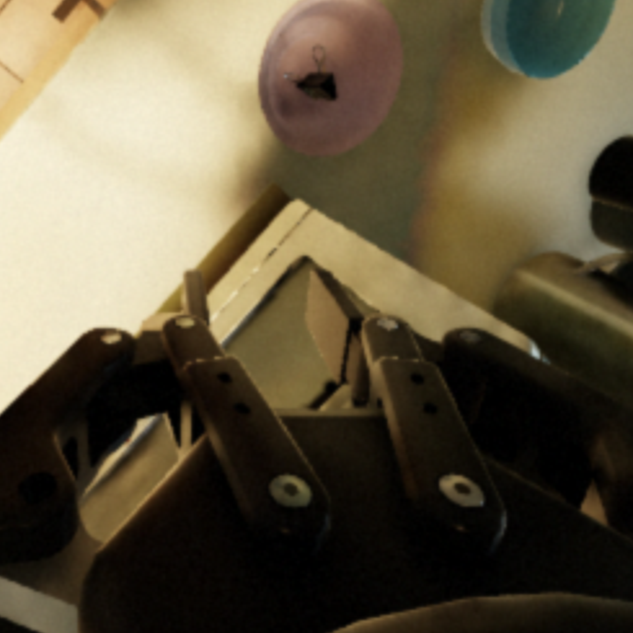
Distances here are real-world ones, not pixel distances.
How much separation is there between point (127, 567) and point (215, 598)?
0.040ft

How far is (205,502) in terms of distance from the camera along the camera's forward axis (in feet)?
0.256

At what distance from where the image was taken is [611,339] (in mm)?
552

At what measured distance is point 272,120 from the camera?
33.8 cm

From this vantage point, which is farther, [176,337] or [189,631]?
[176,337]

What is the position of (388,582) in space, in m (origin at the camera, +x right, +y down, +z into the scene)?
(0.007, 0.034, 0.075)

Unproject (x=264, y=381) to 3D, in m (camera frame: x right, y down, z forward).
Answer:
(-0.041, 0.037, 0.320)

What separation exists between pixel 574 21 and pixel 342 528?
0.518 meters

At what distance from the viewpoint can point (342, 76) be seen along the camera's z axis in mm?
387

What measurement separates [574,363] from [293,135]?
384 millimetres

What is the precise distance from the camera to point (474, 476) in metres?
0.086

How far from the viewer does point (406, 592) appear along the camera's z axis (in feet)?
0.244

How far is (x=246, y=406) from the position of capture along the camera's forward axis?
0.089m

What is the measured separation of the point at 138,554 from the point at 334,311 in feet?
0.307

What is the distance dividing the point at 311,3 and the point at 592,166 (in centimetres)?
40.3

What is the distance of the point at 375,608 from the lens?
0.071 m

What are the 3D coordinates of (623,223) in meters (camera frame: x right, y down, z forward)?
(0.304, -0.113, 0.611)

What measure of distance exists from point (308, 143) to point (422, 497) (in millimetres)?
329

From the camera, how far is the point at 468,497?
0.267 ft
